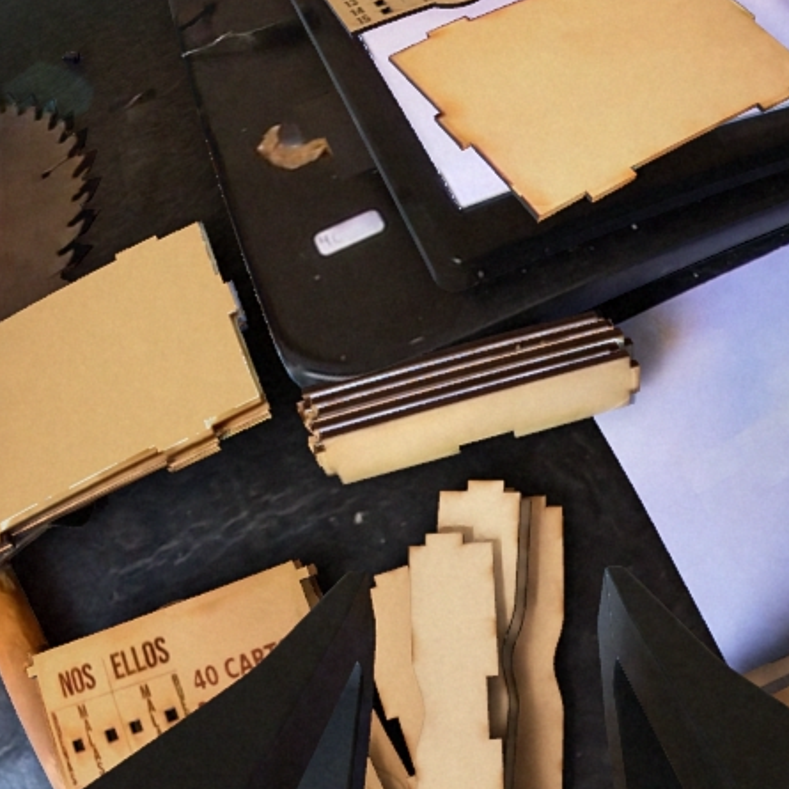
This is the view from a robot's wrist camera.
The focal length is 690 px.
What is the distance that the fingertips are from the wooden strip at <531, 683>, in centimeters? Number only.
Answer: 7.4
What is the distance that the fingertips are from the plain board at <178, 337>, in centimeters? Number only.
Answer: 13.6
What is the distance that the fingertips are from the spot at <766, 520>, in centimeters? Number only.
Answer: 11.0
What is the distance that the fingertips are from the spot at <433, 343>, in centimeters? Number only.
Answer: 9.1
